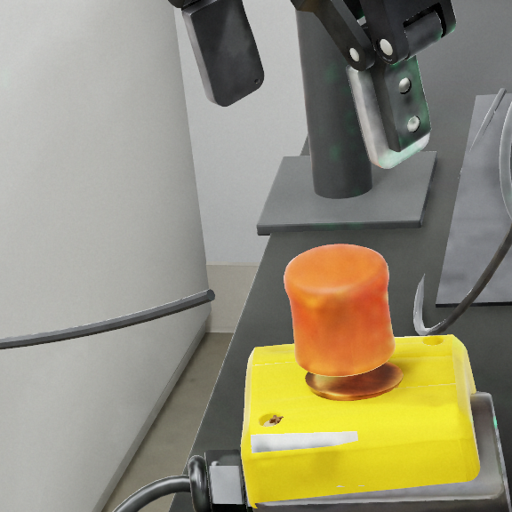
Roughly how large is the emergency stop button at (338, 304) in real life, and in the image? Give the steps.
Actual size ~ 4.7 cm
Edge pixels: (332, 244), (347, 375)
Size in pixels = sqrt((347 - 332)**2 + (375 - 244)**2) = 132 px
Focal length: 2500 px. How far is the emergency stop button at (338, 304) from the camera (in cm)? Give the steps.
Depth = focal length * actual size / size in pixels = 2500 * 4.7 / 132 = 89.0 cm
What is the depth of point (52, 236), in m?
2.39
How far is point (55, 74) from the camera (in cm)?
239.7
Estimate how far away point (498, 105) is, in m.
1.25
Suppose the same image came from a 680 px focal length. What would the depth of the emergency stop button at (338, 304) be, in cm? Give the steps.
Depth = focal length * actual size / size in pixels = 680 * 4.7 / 132 = 24.2 cm
